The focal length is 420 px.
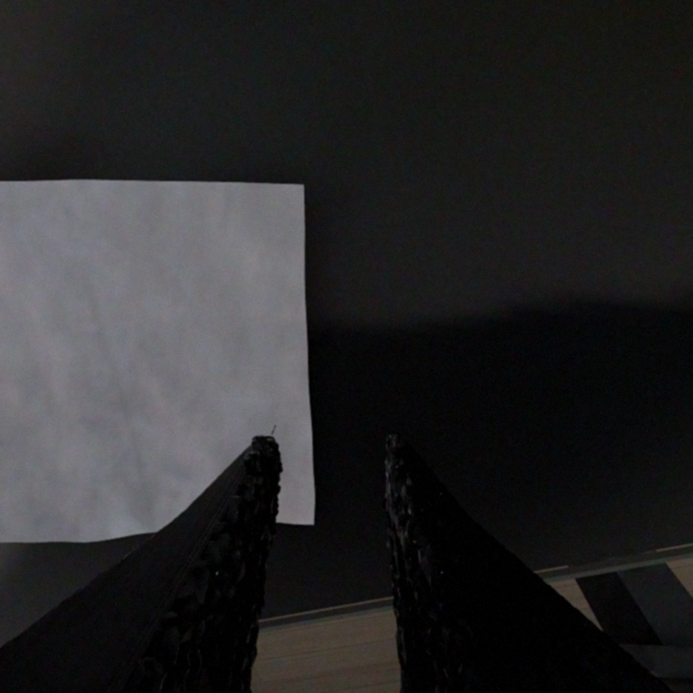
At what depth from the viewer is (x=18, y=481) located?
0.437 ft

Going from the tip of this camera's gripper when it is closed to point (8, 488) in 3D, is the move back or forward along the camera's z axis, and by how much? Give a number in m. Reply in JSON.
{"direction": "forward", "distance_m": 0.033}

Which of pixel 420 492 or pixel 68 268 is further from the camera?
pixel 68 268

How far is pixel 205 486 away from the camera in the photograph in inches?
5.51

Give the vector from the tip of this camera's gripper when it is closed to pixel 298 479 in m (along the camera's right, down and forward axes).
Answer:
(-0.012, 0.018, 0.038)

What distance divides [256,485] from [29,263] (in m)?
0.081

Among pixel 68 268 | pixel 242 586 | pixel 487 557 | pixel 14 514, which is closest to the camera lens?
pixel 487 557

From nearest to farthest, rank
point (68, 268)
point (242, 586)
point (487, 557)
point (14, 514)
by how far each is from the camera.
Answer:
point (487, 557) → point (242, 586) → point (68, 268) → point (14, 514)

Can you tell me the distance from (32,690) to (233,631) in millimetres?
46

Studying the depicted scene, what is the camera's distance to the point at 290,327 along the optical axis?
113 millimetres

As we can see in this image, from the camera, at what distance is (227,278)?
0.352ft

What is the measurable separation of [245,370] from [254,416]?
1.6 centimetres

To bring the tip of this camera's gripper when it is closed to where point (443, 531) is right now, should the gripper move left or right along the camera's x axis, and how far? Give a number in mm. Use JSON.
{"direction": "right", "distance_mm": 18}

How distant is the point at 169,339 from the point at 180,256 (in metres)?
0.024

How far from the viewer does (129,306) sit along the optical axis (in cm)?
11.0

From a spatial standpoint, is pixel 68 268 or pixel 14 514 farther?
pixel 14 514

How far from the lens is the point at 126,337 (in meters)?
0.115

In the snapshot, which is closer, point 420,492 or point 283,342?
point 420,492

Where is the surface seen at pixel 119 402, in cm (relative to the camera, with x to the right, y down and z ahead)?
(-6.7, 1.7, 12.4)

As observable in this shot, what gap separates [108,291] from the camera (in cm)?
10.8

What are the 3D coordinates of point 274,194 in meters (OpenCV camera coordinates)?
(-0.017, -0.036, 0.099)

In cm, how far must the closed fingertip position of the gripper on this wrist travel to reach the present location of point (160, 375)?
5.6

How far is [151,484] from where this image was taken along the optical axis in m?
0.137

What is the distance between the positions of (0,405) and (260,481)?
9.6cm

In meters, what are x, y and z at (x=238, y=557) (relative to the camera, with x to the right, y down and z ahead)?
(-0.017, 0.034, 0.067)

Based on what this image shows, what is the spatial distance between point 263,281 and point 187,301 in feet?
0.069

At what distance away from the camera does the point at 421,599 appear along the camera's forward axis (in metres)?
0.061
